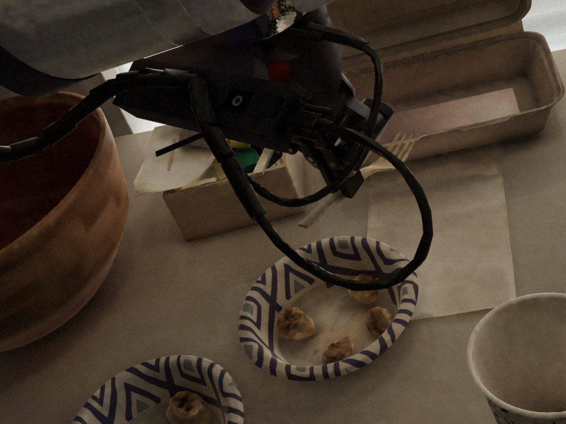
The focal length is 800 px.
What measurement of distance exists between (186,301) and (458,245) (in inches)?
10.17

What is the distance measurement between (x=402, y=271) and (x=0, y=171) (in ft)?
2.041

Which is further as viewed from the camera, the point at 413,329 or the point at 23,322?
the point at 23,322

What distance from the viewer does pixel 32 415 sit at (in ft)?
2.328

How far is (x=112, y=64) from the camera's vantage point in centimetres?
41.2

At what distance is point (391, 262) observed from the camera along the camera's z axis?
26.08 inches

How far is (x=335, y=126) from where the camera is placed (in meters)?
0.439

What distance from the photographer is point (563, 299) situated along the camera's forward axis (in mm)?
485

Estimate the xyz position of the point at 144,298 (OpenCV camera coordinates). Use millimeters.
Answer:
(-135, 85, 782)

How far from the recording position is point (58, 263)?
690 mm

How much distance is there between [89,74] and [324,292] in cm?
34.7

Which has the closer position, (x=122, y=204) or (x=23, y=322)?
(x=23, y=322)

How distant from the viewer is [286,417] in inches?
24.52

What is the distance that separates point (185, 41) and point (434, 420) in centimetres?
33.5

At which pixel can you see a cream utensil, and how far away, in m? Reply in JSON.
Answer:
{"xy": [304, 224], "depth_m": 0.614}

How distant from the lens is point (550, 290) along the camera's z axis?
0.636m

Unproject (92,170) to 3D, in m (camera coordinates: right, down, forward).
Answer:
(-0.167, -0.037, 0.703)
